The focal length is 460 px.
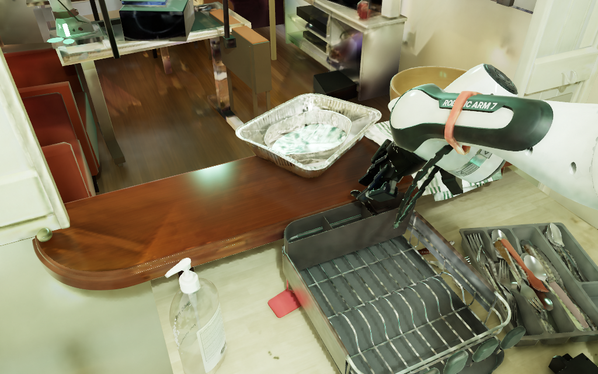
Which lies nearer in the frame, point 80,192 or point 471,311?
point 471,311

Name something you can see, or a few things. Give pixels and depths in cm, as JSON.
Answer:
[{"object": "foil tray", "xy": [251, 134], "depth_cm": 114.3}, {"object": "clear soap pump bottle", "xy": [195, 339], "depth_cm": 76.4}, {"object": "grey dish rack", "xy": [402, 326], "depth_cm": 91.1}]

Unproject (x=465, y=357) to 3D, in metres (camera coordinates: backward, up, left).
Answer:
(-0.731, -0.271, -0.264)

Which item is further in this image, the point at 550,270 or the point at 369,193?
the point at 550,270

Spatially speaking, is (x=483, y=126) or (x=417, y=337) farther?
(x=417, y=337)

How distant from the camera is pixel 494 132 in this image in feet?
1.655

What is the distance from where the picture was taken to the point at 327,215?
3.183 feet

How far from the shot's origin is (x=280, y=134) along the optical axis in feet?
3.967

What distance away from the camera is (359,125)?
1216mm

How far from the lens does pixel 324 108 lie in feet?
4.162

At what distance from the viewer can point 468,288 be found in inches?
36.52

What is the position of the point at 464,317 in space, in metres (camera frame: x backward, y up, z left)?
(-0.931, -0.263, -0.335)

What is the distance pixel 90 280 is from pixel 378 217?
0.570 metres

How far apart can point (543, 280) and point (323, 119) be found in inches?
25.43

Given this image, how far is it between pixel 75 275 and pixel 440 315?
692 millimetres

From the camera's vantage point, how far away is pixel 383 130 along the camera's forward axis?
4.013ft

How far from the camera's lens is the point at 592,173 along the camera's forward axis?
16.99 inches

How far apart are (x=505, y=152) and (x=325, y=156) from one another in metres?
0.579
